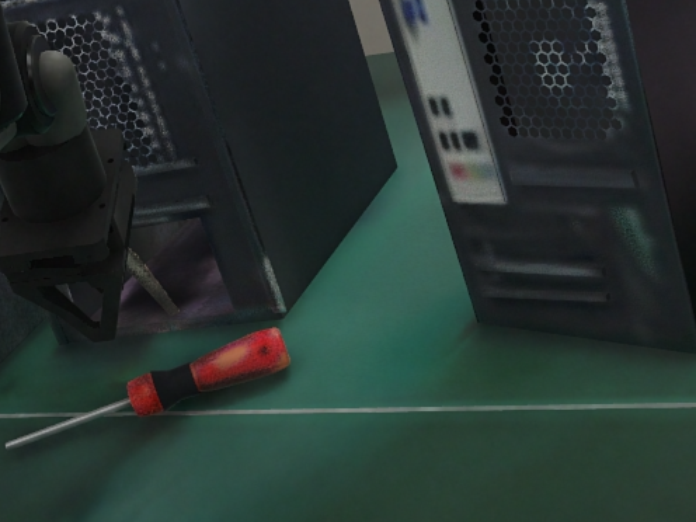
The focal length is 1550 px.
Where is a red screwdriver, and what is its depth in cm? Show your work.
Location: (235, 357)
Edge pixels: (5, 442), (284, 345)
Apparent span = √((284 − 5)² + (442 − 345)²) = 295 px
True span ≈ 19.2 cm
Depth = focal length × true span ÷ apparent span = 1550 × 19.2 ÷ 295 = 100.9 cm
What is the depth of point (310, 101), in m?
1.131
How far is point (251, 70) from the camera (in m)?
1.060
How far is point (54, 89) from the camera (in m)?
0.782
